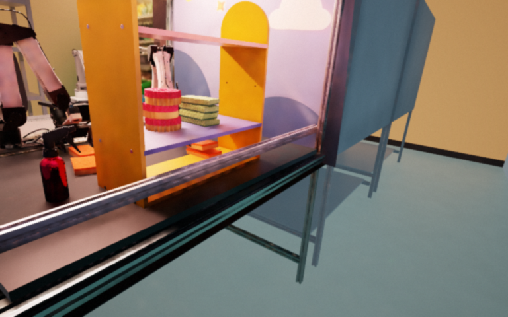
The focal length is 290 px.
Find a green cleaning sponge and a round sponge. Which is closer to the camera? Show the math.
Green cleaning sponge: pixel (194, 107), depth ≈ 92.9 cm
Round sponge: pixel (163, 123), depth ≈ 81.8 cm
Compare the depths: 81.8 < 92.9
Closer: round sponge
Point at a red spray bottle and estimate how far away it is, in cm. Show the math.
Pixel: (54, 174)
Endpoints: (51, 157), (57, 202)
Size in the image = √((57 − 51)² + (202 − 157)²) = 45 px
Actual size ≈ 11.0 cm
Distance from the camera = focal length × actual size / size in the image = 290 × 11.0 / 45 = 70.9 cm
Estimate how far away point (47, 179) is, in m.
0.672
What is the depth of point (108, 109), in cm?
68.4
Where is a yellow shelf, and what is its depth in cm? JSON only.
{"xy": [106, 98], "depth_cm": 67.6}
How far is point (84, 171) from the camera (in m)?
0.861
